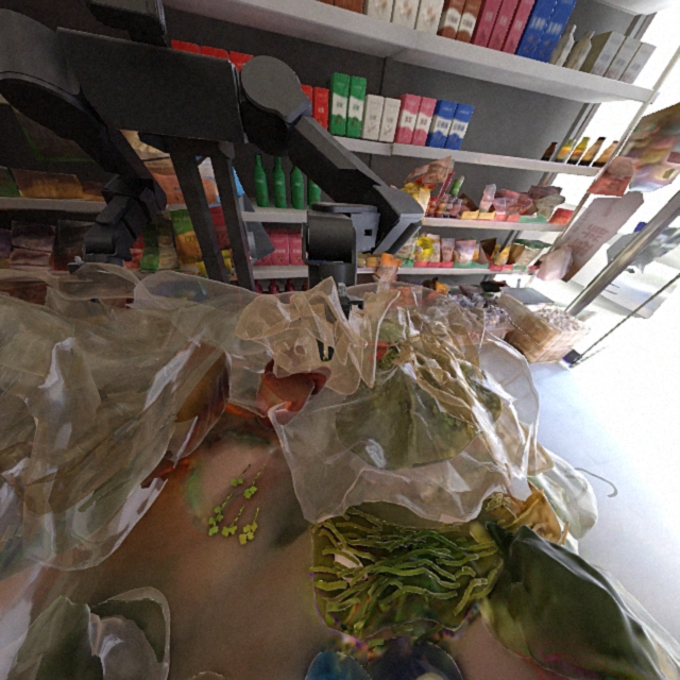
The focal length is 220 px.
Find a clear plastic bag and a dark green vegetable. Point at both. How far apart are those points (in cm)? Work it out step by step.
Clear plastic bag: at (438, 423), depth ≈ 30.7 cm
Dark green vegetable: at (541, 611), depth ≈ 25.7 cm
Difference across the image ≈ 22.4 cm
Depth difference = 30.7 − 25.7 = 5.0 cm
Straight-line distance = √(difference across the image² + depth difference²) = √(22.4² + 5.0²) = 23.0 cm
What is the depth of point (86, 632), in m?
0.194
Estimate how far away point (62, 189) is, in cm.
101.9
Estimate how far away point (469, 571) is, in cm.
28.3
